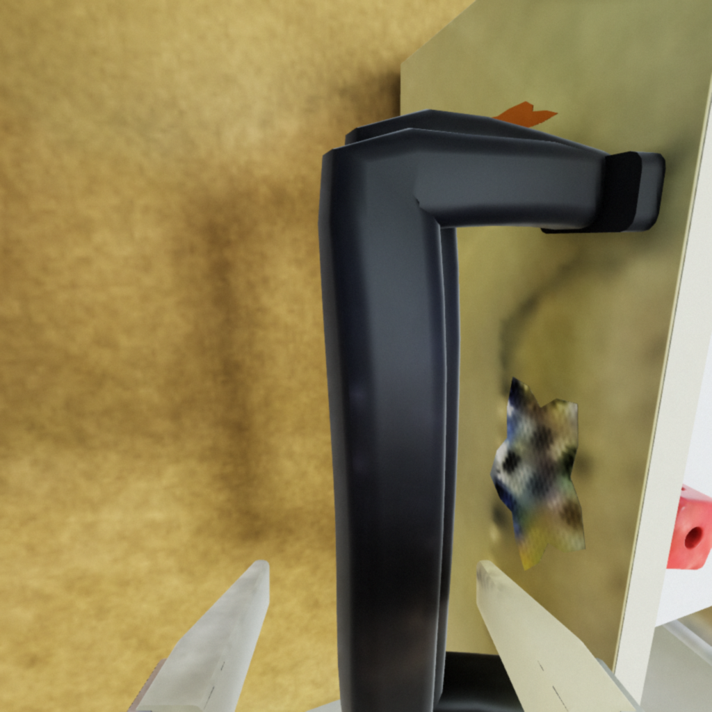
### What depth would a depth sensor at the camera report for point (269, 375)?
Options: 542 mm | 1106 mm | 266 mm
266 mm

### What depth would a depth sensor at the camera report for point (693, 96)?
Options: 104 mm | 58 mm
104 mm

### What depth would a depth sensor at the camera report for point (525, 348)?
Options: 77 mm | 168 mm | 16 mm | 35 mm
168 mm

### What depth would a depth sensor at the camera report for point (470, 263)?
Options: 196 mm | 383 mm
196 mm

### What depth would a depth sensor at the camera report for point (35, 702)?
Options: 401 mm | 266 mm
266 mm

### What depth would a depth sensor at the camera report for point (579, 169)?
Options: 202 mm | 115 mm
115 mm

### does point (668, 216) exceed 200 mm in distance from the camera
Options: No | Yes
No

